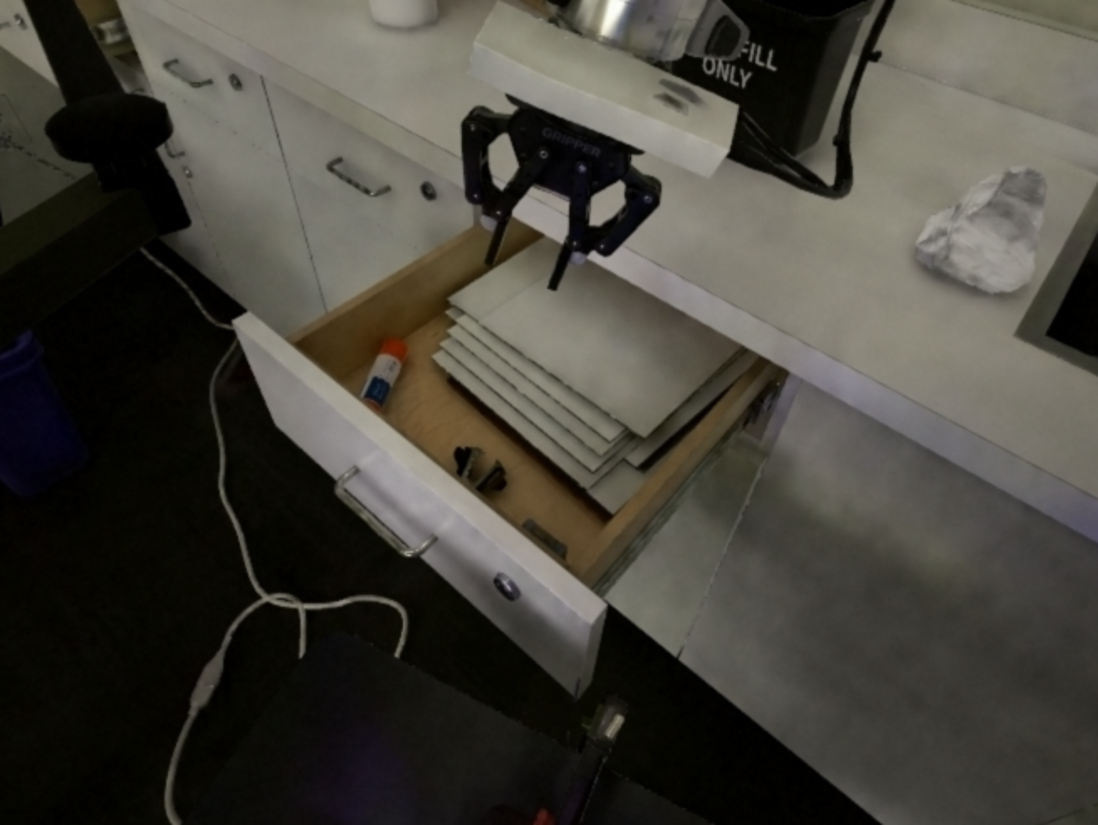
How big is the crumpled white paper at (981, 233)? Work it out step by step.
Real span ≈ 10.0 cm
Edges: (966, 283), (1000, 171)
Apparent span = √((1000 − 966)² + (283 − 171)²) = 117 px
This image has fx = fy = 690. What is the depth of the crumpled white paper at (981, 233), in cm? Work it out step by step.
Distance from the camera = focal length × real span ÷ apparent span = 690 × 10.0 ÷ 117 = 59.0 cm
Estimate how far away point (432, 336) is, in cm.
77.6
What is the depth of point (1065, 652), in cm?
60.9
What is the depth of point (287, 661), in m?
1.20
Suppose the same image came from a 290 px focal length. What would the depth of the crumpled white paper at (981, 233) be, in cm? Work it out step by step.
Distance from the camera = focal length × real span ÷ apparent span = 290 × 10.0 ÷ 117 = 24.8 cm
